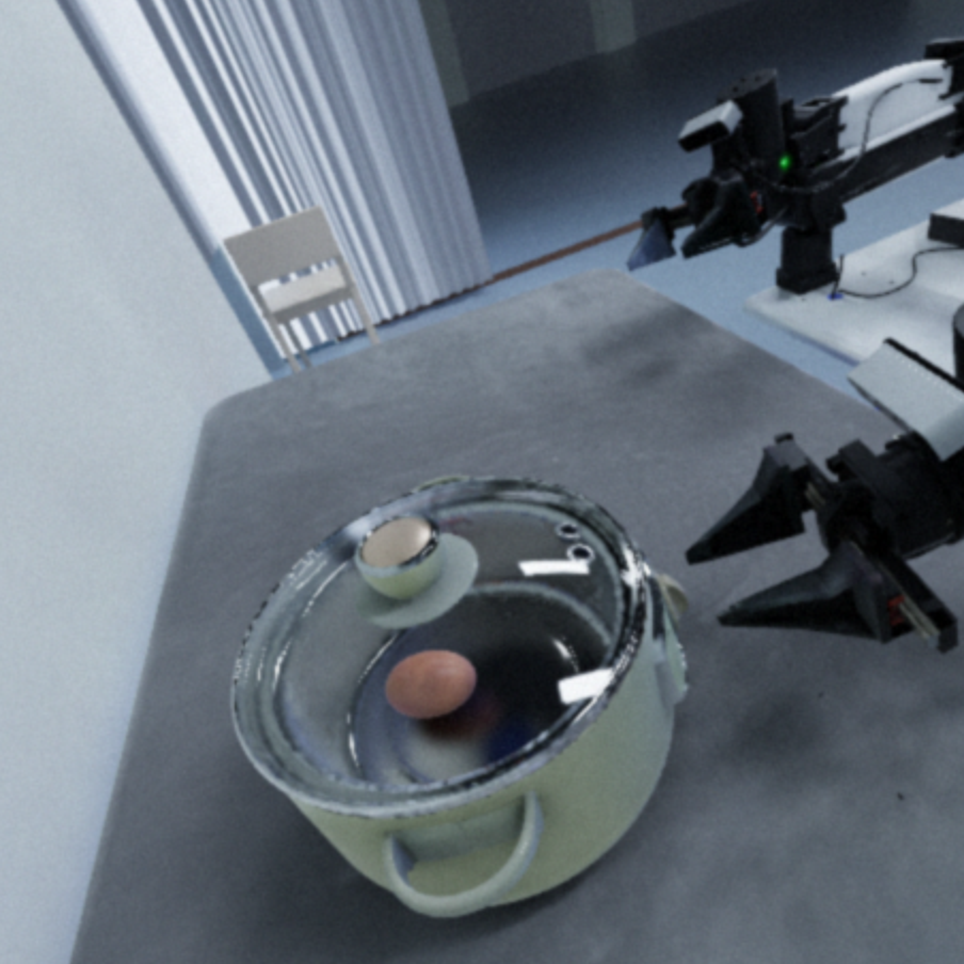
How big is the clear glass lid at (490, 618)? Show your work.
Physical span ≈ 22.8 cm
Edge pixels: (241, 744), (632, 548)
Span in the image = sqrt((632 - 241)^2 + (744 - 548)^2) = 437 px
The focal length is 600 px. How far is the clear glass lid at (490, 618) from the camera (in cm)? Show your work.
Distance from the camera = focal length * physical span / span in the image = 600 * 22.8 / 437 = 31.3 cm
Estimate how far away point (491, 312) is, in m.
1.041
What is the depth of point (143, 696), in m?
0.551
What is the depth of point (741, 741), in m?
0.384
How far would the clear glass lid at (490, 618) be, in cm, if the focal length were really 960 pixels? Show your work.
Distance from the camera = focal length * physical span / span in the image = 960 * 22.8 / 437 = 50.1 cm
